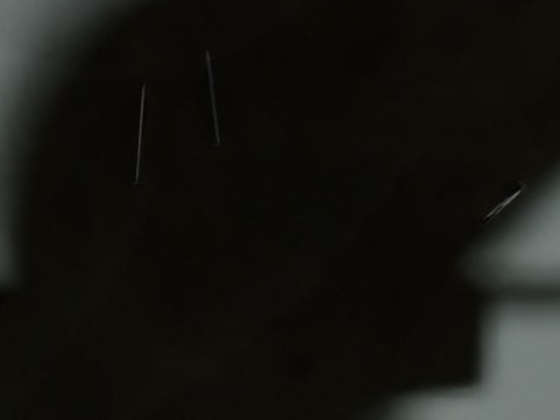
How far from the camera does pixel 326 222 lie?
0.207m

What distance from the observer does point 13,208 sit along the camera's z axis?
0.656ft

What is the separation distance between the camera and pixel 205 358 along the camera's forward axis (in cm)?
21.2

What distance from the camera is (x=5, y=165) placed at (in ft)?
0.649

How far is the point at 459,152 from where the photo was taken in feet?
0.678

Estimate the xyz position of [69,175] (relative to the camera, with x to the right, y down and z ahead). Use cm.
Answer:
(-5.2, -0.9, 19.9)

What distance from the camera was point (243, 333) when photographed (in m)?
0.211

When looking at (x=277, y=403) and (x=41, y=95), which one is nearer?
(x=41, y=95)

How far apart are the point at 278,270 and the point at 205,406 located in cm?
4.2

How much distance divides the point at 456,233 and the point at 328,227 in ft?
0.105

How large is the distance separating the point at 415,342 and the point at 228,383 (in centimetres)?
5.0

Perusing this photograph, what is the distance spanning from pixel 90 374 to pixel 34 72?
7.8cm

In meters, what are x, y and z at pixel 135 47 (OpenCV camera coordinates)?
(-0.034, -0.038, 0.195)

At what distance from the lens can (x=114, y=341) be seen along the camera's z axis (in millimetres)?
209

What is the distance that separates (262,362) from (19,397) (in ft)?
0.214

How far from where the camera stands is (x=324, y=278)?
0.210 metres

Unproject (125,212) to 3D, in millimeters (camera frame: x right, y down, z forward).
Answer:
(-39, 1, 202)

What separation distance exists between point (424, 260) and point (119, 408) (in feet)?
0.290

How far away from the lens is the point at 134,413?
0.699ft
